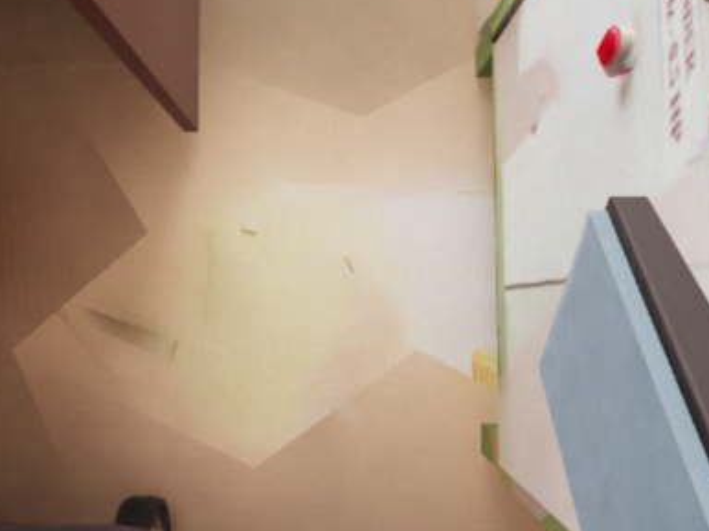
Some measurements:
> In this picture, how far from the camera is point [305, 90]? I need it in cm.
~111.8 centimetres
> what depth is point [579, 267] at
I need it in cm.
~9.2 centimetres
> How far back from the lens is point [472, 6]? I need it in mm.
~1131 millimetres
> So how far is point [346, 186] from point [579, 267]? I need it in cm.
~103.0 centimetres
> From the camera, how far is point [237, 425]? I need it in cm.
~110.0 centimetres
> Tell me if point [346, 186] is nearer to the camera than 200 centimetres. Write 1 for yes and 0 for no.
1
